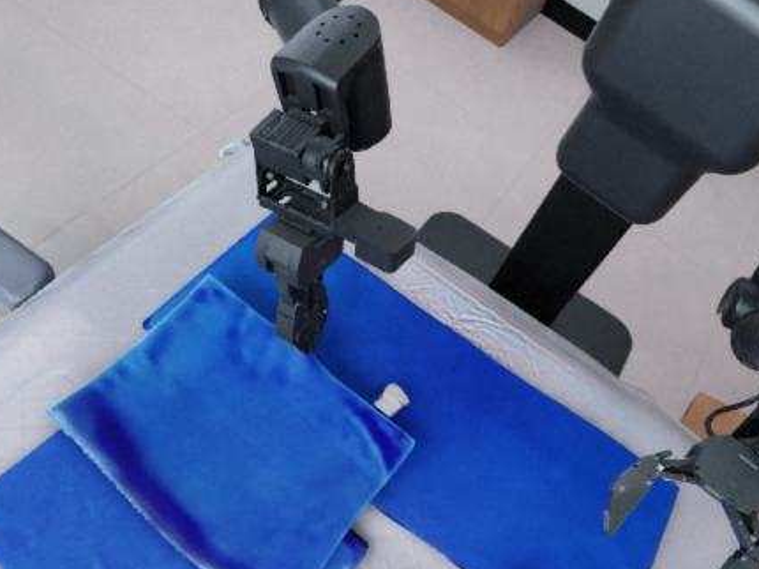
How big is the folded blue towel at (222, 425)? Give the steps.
Real size ≈ 33.2 cm
Edge pixels: (135, 343), (342, 539)
Size in the image = √((342 − 135)² + (539 − 343)²) = 285 px
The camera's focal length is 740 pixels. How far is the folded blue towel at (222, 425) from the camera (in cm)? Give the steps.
Distance from the camera = focal length × real size / size in the image = 740 × 33.2 / 285 = 86.2 cm
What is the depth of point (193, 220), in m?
1.02
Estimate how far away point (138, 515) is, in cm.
77.8
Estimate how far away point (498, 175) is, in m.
2.47
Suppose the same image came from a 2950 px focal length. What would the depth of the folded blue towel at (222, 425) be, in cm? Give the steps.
Distance from the camera = focal length × real size / size in the image = 2950 × 33.2 / 285 = 343.6 cm
